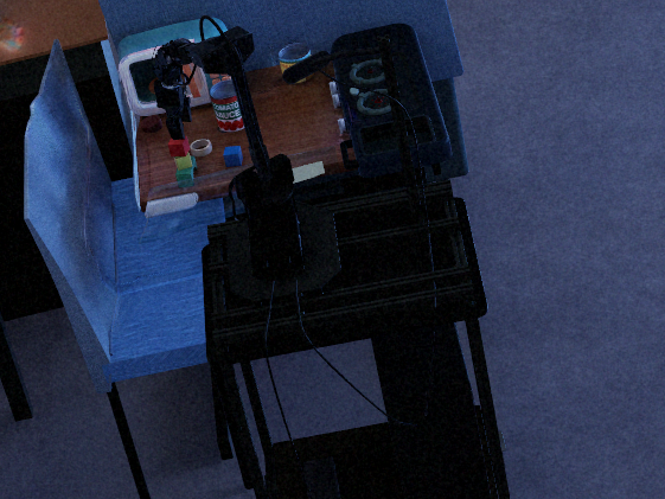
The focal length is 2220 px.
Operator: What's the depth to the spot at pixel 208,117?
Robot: 4.46 metres
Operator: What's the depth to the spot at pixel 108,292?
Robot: 4.43 metres
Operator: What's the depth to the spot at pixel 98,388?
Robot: 4.34 metres
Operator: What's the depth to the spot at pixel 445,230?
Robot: 4.02 metres
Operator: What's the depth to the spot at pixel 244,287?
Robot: 3.94 metres
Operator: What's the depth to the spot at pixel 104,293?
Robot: 4.41 metres
